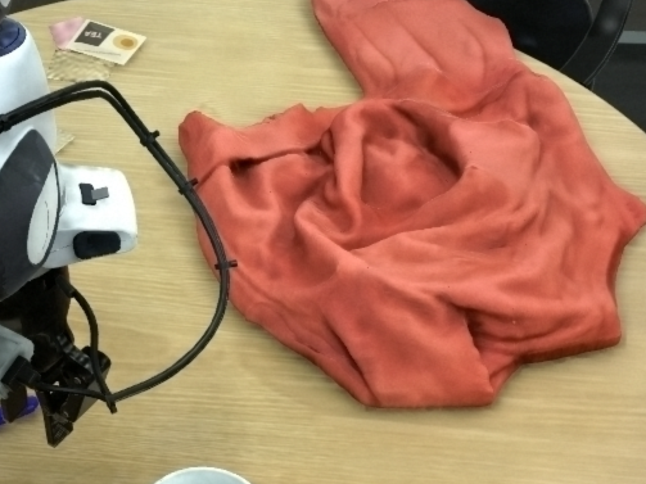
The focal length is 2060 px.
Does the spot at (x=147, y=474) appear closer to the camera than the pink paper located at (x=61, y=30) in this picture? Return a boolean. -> true
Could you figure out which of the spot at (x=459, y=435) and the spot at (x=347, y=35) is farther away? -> the spot at (x=347, y=35)
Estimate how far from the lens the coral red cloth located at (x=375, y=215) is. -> 178 cm
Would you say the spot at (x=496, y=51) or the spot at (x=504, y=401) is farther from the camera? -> the spot at (x=496, y=51)
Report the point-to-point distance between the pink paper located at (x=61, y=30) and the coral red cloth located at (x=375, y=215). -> 43 cm
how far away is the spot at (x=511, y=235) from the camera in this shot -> 174 cm
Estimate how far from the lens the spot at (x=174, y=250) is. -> 180 cm
